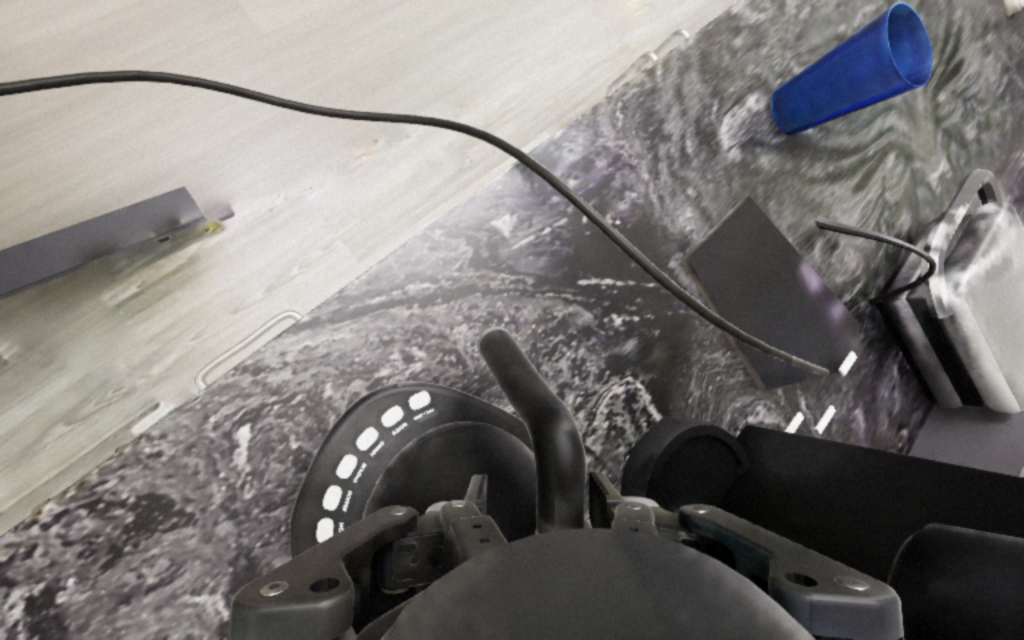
Q: From where this photo was taken, how far away is the power cord at pixel <626, 246>?
A: 34.1cm, roughly.
Q: From where this photo was taken, how far away is the blue cup?
A: 42.6cm, roughly.
Q: From where this photo was taken, how far away is the silver handle at pixel <266, 327>?
A: 40.8cm, roughly.
Q: Can I get the width of the blue cup?
A: I'd put it at 7.2cm.
